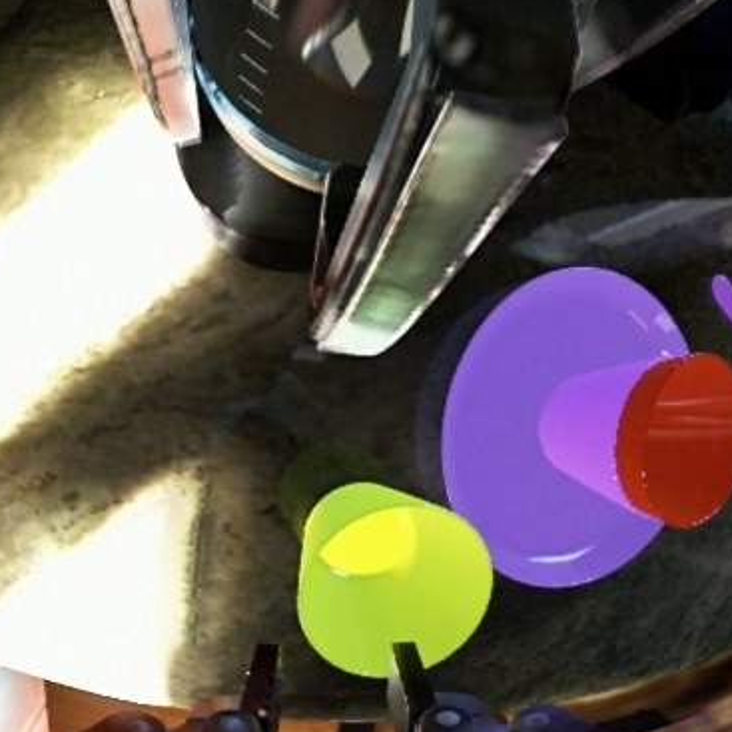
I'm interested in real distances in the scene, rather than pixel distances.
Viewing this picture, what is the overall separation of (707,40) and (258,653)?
49.6cm

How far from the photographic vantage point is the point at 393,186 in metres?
0.09

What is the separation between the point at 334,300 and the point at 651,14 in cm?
15.7

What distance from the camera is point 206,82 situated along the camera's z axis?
6.75 inches

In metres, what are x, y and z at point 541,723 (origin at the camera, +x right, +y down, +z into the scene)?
(0.038, 0.076, 0.087)

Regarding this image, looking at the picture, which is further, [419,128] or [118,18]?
[118,18]

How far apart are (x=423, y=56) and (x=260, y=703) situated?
5.26 inches

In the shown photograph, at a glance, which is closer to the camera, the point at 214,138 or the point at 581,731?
the point at 581,731

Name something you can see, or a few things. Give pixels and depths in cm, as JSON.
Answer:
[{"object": "yellow-green cup", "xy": [377, 563], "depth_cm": 26.7}, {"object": "purple cup", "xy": [579, 399], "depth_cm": 24.2}, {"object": "red cup", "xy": [663, 459], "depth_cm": 24.5}]

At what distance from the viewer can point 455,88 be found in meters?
0.06

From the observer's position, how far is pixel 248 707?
10.0 centimetres

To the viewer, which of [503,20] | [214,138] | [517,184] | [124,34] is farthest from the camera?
[214,138]

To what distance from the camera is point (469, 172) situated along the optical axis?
7.7 centimetres

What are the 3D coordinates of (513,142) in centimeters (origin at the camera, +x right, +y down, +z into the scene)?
(2.3, -3.3, 6.9)

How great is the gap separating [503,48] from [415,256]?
5.0cm

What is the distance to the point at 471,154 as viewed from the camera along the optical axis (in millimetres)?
73

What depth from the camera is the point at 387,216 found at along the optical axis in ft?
0.32

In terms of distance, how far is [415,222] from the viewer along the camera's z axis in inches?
3.63
